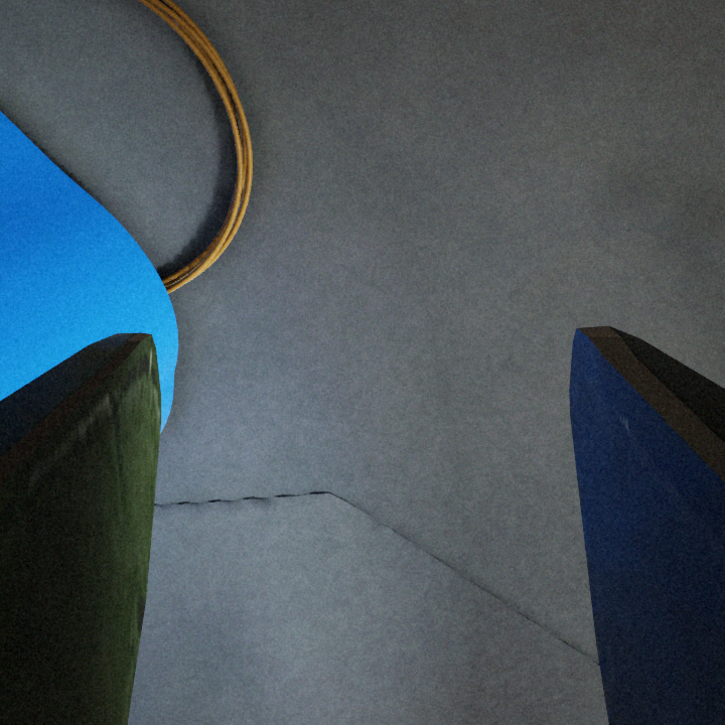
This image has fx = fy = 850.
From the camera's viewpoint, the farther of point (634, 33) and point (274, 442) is point (274, 442).
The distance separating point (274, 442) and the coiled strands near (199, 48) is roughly 6.3 in.
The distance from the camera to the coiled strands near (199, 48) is 10.6 in.
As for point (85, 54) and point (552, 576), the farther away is point (552, 576).
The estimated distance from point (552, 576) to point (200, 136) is 10.1 in.
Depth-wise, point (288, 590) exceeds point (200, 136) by 3.9 in.
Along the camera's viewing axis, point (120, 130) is 11.4 in out.
